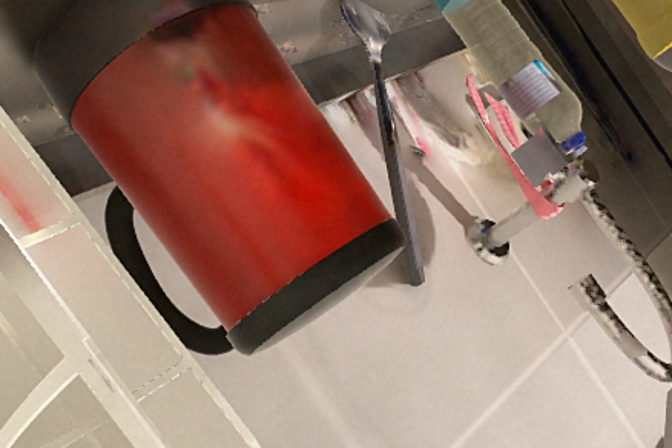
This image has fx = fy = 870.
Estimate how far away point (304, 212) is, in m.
0.480
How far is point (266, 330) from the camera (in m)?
0.483
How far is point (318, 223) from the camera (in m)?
0.482
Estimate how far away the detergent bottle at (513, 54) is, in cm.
87.0
